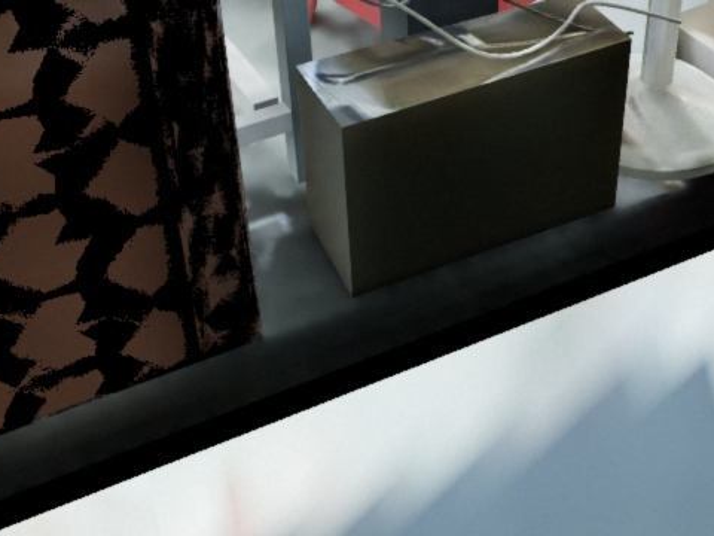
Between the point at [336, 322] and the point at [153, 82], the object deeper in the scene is the point at [336, 322].
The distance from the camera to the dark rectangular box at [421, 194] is 1.72 m.
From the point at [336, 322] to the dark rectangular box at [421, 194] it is 0.20 m.
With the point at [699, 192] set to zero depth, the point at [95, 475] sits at -0.34 m.
